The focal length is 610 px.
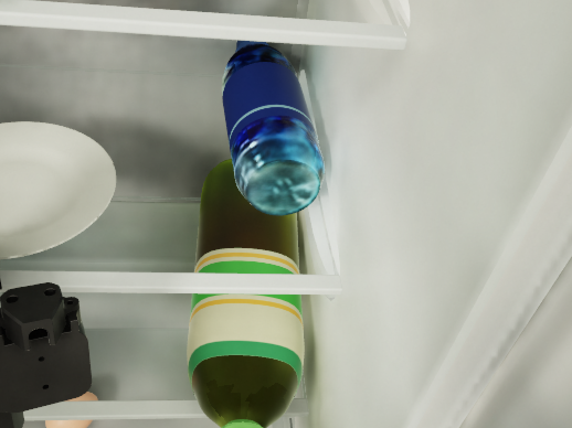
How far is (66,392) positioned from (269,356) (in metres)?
0.190

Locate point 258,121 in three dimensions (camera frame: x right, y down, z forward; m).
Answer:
(-0.021, -0.070, 0.469)

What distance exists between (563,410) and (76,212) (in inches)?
14.15

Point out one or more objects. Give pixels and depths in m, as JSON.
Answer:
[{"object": "blue plastic water bottle", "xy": [271, 87], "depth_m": 0.497}, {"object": "green bottle", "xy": [247, 346], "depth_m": 0.486}]

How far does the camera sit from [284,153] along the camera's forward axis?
1.463 feet

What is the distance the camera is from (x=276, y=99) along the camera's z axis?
0.485 meters

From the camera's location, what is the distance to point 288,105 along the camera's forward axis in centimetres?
48.4

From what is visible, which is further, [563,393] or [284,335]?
[284,335]

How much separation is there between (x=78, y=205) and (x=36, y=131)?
0.323ft

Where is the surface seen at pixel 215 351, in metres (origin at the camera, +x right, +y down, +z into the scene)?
(-0.056, 0.109, 0.485)

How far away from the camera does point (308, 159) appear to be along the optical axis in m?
0.453

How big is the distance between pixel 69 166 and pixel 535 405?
40.1 centimetres

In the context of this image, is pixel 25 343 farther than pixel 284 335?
No

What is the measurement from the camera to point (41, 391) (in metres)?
0.323

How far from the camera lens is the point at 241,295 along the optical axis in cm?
51.7

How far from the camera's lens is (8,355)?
0.303 metres

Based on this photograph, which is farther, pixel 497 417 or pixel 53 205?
pixel 53 205

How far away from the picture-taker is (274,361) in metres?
0.487
